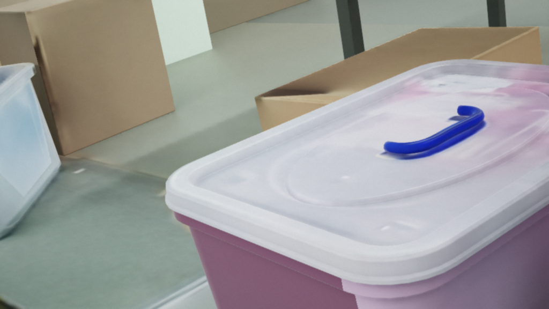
Input: Which has more distance from the camera: the spot at (538, 68) or the spot at (509, 124)?
1. the spot at (538, 68) 2. the spot at (509, 124)
Output: 1
Input: Work out which of the storage box lid near (398, 163) and the spot at (399, 255) is closer to the camera.
1. the storage box lid near (398, 163) 2. the spot at (399, 255)
Output: 2
Input: What is the depth value of the spot at (510, 224)?
1. 0.706 metres 2. 2.516 metres 3. 0.374 metres 4. 1.333 metres
Output: 1
Input: Quick one: the spot at (411, 256) nearer the lens than the spot at (282, 255)?
1. Yes 2. No
Output: 1
Input: How far is the storage box lid near (398, 163) from the spot at (411, 256)?
1. 0.228 metres 2. 0.114 metres 3. 0.057 metres
Output: 1
Input: how far away is the spot at (292, 295) from the camera in this shot
1. 1.236 metres 2. 0.329 metres 3. 0.795 metres 4. 0.511 metres
Output: 3
Input: Between the spot at (292, 295) and the spot at (510, 224), what's the distance?
1. 0.227 metres 2. 0.734 metres 3. 0.408 metres 4. 0.127 metres
Output: 1
